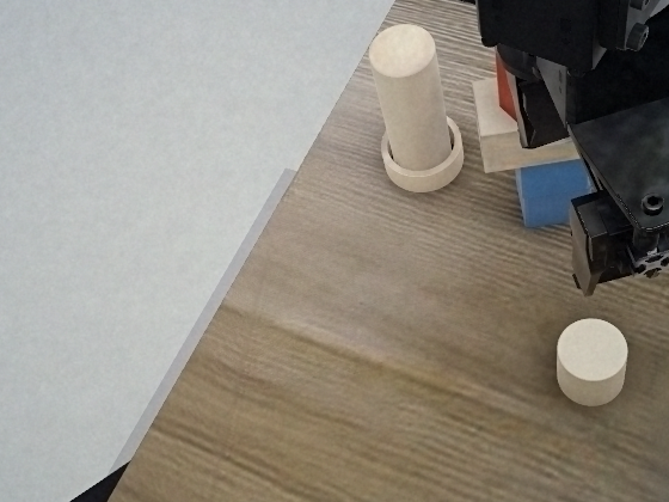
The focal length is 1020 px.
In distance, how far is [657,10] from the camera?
23.6 centimetres

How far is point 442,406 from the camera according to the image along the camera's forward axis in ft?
1.502

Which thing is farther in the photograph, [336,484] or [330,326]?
[330,326]

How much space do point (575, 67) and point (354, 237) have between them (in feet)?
0.946

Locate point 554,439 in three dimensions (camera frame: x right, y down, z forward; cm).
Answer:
(9.5, 8.1, 44.1)

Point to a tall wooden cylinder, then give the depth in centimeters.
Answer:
(424,148), 48.8 centimeters

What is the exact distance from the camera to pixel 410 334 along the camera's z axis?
478 mm

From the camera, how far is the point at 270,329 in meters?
0.494

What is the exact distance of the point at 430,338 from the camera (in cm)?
47.5

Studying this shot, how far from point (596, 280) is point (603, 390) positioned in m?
0.141

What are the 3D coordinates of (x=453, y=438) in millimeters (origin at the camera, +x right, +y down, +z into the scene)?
(52, 83, 450)

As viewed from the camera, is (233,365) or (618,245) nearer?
(618,245)

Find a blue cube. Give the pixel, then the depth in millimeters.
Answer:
(571, 172), 451 millimeters

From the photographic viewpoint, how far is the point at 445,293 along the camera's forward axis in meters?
0.485

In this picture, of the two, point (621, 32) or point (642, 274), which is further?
point (642, 274)

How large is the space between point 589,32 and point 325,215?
0.310 metres

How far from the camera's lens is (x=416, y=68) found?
44.0cm

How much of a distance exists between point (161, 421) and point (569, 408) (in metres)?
0.188

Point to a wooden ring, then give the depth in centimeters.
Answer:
(416, 177), 50.3 centimeters

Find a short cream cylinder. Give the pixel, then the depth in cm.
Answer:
(582, 372), 42.2 cm

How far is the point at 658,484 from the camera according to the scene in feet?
1.391
